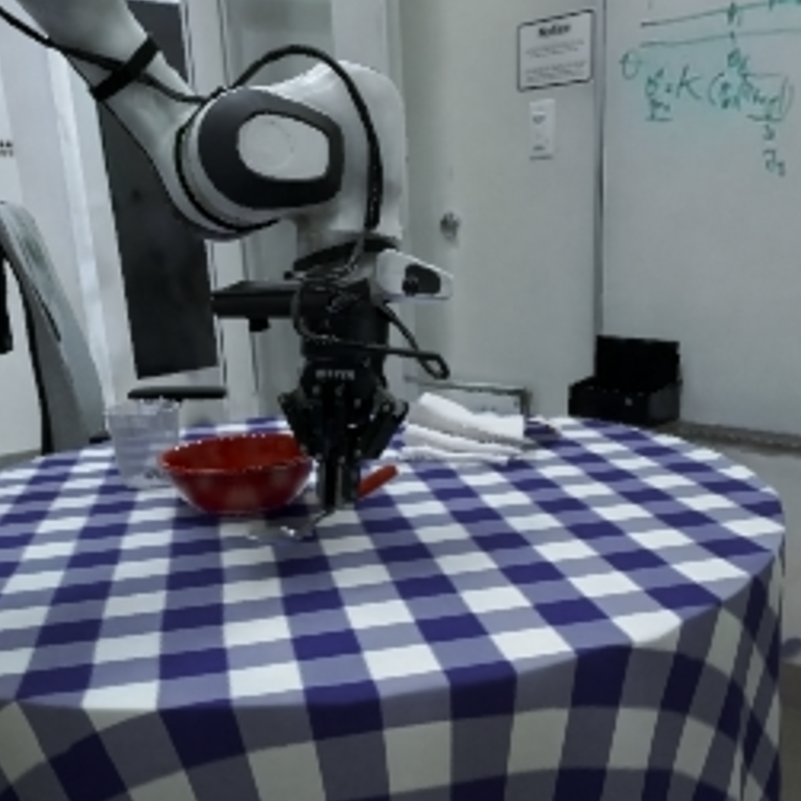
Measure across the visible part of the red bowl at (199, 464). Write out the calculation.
Real size ≈ 13.4 cm
Opposite edges: (169, 475), (308, 475)
Size in pixels = 308 - 169 = 139 px
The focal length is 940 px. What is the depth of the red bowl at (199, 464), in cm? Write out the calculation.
Distance = focal length * real size / size in pixels = 940 * 13.4 / 139 = 90.6 cm
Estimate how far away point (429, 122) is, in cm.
231.5
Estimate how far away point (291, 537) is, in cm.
78.6
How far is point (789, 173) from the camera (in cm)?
170.7
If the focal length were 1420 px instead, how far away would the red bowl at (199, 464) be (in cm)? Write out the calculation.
Distance = focal length * real size / size in pixels = 1420 * 13.4 / 139 = 136.9 cm
